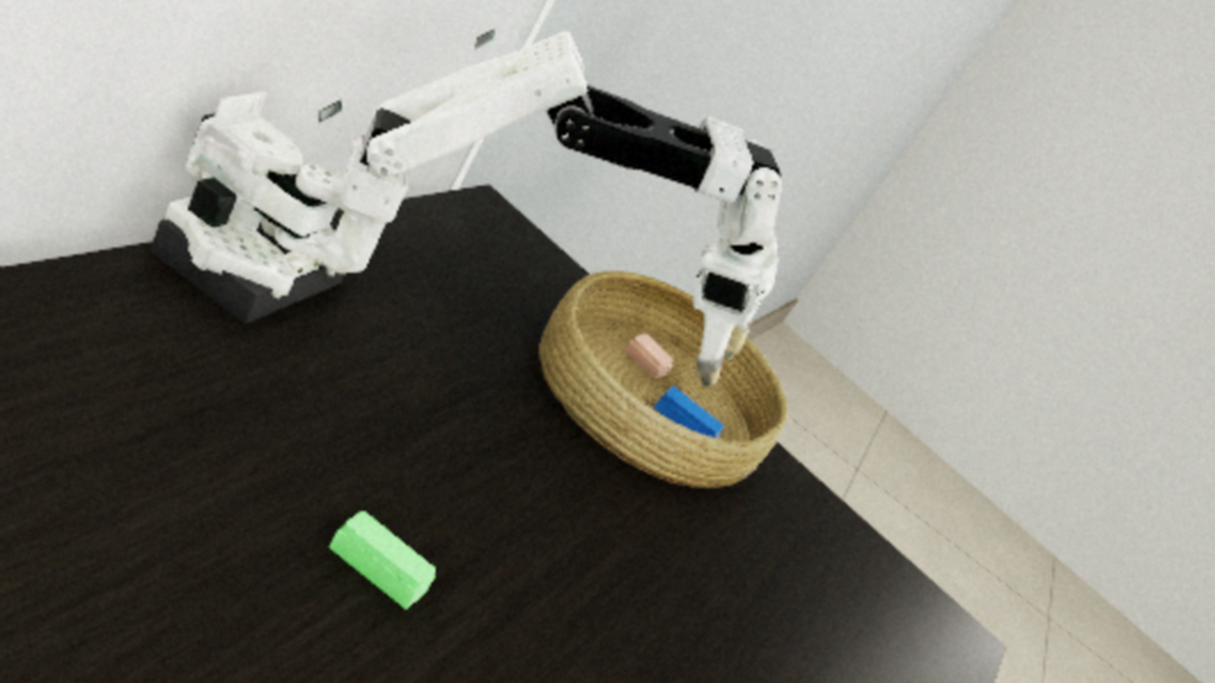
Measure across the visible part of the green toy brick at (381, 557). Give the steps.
True span ≈ 5.6 cm
Endpoints: (343, 526), (423, 591)
Span in the image = √((423 - 343)² + (591 - 526)²) = 103 px
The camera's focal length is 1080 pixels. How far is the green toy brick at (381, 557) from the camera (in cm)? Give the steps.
Distance from the camera = focal length · true span / span in the image = 1080 · 5.6 / 103 = 58.7 cm
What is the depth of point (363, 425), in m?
0.69
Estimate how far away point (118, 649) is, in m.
0.50
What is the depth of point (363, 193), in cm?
68.3
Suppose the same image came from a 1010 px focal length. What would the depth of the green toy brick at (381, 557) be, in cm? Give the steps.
Distance from the camera = focal length · true span / span in the image = 1010 · 5.6 / 103 = 54.9 cm
